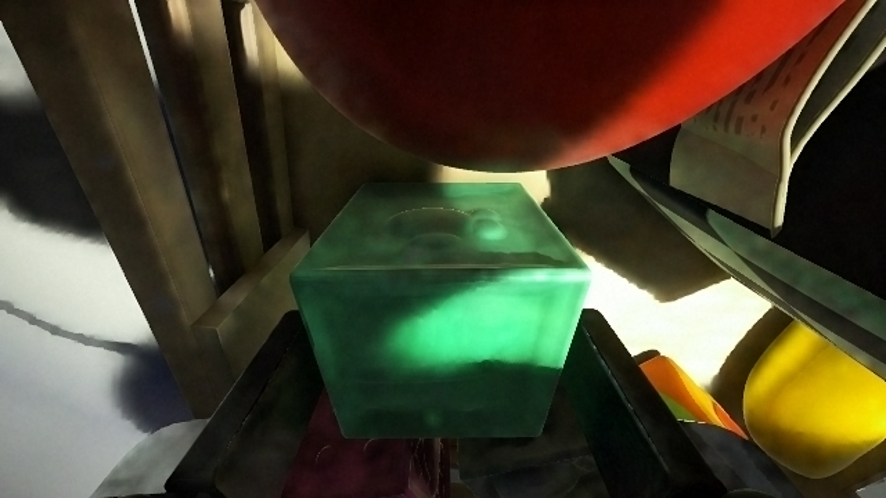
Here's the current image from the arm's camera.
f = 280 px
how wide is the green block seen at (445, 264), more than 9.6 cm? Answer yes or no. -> no
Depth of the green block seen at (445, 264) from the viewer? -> Depth: 0.05 m.
